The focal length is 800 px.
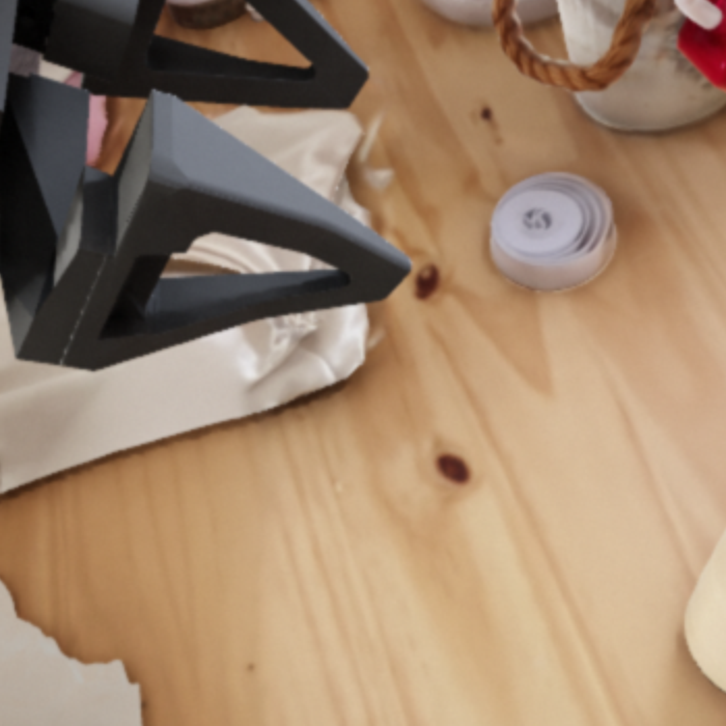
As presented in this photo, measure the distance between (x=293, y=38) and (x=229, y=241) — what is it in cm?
21.4

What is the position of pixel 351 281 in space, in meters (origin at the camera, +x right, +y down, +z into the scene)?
(-0.003, -0.019, 0.192)

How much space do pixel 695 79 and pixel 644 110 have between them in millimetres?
29

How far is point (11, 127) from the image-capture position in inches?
7.27

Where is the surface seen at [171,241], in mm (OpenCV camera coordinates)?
(-36, -22, 149)

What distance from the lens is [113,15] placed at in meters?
0.16

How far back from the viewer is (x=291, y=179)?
0.17 m

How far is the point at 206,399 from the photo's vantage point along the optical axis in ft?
1.35

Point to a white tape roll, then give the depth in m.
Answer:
(567,210), 0.407 m

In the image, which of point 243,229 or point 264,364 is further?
point 264,364

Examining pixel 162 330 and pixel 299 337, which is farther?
pixel 299 337

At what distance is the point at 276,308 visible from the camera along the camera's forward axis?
193 millimetres

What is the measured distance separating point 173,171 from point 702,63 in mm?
304

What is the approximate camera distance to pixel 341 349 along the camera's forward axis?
1.312 ft

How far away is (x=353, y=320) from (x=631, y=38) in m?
0.17

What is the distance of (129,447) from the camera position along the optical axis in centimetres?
41.2

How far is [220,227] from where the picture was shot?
0.15 meters
